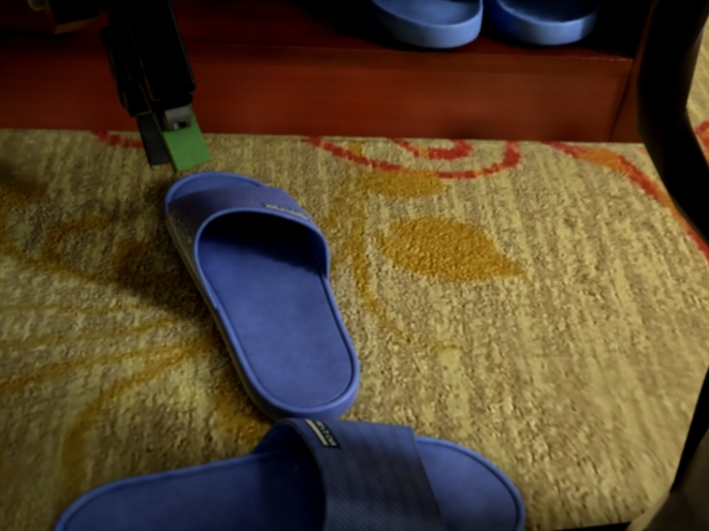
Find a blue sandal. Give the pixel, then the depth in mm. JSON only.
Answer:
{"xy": [218, 226], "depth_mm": 692}

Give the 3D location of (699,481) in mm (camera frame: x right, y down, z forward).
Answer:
(155, 97, 391)

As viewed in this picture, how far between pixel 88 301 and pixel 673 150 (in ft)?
1.485

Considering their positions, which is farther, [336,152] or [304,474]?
[336,152]

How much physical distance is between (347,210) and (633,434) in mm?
290

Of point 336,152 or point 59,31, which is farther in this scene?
point 336,152

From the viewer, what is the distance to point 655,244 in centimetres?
72.1

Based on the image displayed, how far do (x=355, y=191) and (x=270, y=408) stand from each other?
246 mm

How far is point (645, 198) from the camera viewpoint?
2.511 ft

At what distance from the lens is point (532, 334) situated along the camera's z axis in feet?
2.099

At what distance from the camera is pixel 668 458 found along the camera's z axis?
0.565m

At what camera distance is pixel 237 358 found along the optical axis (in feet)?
1.925

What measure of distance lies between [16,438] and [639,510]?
383mm

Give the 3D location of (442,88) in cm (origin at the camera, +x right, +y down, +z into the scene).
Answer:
(7.7, -15.5, 77.7)

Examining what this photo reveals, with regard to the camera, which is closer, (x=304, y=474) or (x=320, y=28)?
(x=304, y=474)

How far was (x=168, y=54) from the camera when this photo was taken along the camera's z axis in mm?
544

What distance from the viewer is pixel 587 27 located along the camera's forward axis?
0.770 m

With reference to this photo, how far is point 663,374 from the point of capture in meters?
0.617
